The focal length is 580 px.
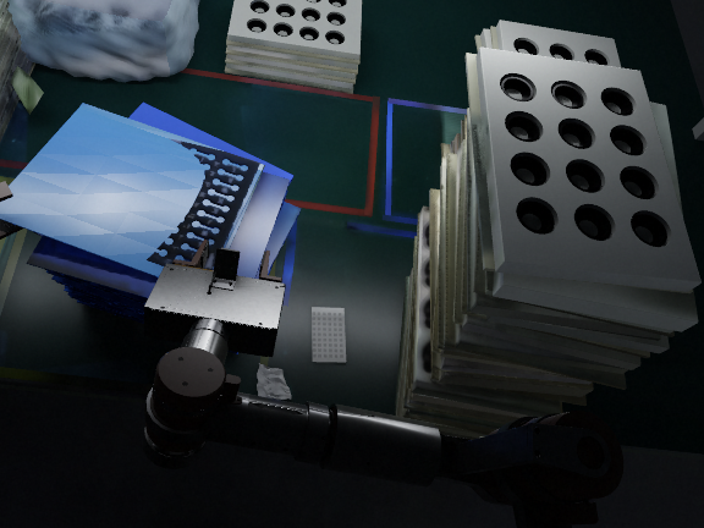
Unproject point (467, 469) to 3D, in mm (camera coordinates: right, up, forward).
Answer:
(103, -184, 523)

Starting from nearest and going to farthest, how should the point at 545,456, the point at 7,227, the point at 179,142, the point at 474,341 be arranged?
the point at 545,456 → the point at 474,341 → the point at 7,227 → the point at 179,142

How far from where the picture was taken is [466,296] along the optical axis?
751mm

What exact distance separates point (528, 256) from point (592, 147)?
197 mm

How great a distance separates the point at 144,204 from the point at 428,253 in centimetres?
47.8

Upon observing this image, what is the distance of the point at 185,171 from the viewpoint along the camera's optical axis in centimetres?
97.2

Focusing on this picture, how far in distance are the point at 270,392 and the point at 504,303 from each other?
563 millimetres

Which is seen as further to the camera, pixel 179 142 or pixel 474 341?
pixel 179 142

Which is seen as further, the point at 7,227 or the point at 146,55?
the point at 146,55

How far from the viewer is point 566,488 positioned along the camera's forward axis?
0.442m

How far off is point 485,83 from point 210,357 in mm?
501

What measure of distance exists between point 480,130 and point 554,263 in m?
0.206

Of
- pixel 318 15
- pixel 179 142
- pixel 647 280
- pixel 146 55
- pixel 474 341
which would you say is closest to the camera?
pixel 647 280

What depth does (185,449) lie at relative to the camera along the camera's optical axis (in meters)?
0.491

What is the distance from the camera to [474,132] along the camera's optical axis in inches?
29.09

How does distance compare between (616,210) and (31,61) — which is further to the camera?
(31,61)

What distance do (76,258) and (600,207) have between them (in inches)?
29.07

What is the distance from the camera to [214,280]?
66.8 cm

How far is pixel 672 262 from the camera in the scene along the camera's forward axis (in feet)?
2.189

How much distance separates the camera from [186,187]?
958 mm

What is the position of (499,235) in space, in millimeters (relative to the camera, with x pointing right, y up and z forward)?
(163, 32, 649)

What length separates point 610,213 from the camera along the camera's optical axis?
2.250 ft

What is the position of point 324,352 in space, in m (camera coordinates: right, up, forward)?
(-0.055, -0.177, 1.163)
